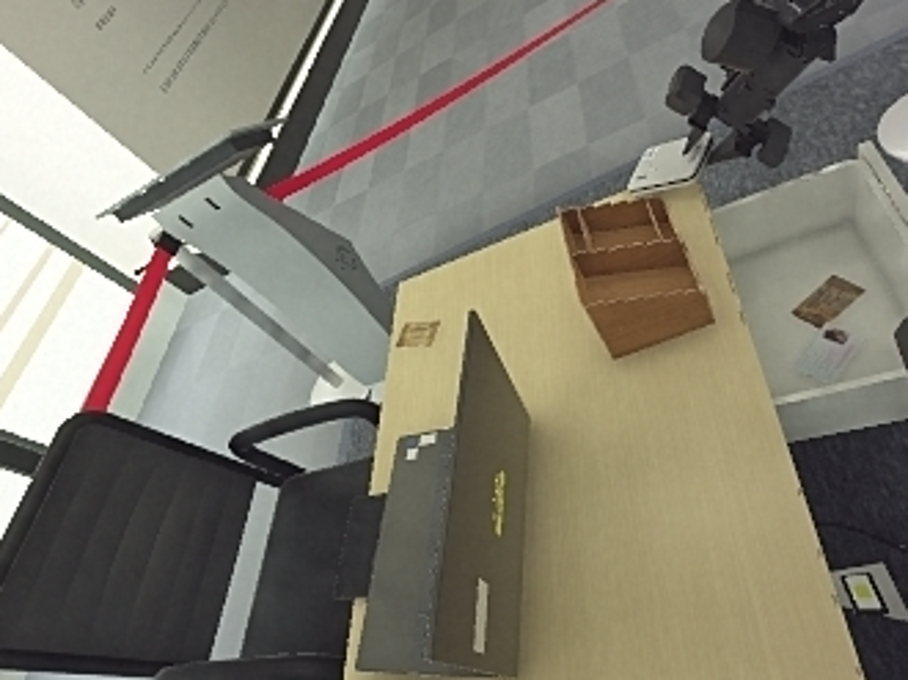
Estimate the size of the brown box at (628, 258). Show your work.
Actual span ≈ 21.9 cm
Edge pixels: (608, 201), (660, 343)
Span in the image = √((660 − 608)² + (343 − 201)²) = 151 px
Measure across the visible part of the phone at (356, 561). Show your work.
Actual span ≈ 14.9 cm
Edge pixels: (350, 599), (369, 495)
Span in the image = √((369 − 350)² + (599 − 495)²) = 106 px
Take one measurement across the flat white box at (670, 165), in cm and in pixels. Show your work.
Actual span ≈ 12.2 cm
Edge pixels: (633, 175), (709, 156)
Span in the image = √((709 − 633)² + (175 − 156)²) = 78 px
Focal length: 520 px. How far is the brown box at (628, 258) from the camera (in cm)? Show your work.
Depth = focal length × actual span ÷ span in the image = 520 × 21.9 ÷ 151 = 75.4 cm
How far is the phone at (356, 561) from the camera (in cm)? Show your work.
Depth = focal length × actual span ÷ span in the image = 520 × 14.9 ÷ 106 = 73.1 cm
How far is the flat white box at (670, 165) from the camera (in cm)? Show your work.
Depth = focal length × actual span ÷ span in the image = 520 × 12.2 ÷ 78 = 81.3 cm
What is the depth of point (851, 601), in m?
1.04
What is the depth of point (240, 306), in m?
1.71
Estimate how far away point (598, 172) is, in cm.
208.4
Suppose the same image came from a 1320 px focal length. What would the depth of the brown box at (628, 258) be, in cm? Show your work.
Depth = focal length × actual span ÷ span in the image = 1320 × 21.9 ÷ 151 = 191.4 cm
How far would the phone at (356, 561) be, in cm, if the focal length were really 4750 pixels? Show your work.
Depth = focal length × actual span ÷ span in the image = 4750 × 14.9 ÷ 106 = 667.7 cm
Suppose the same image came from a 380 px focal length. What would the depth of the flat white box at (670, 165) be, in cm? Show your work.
Depth = focal length × actual span ÷ span in the image = 380 × 12.2 ÷ 78 = 59.4 cm
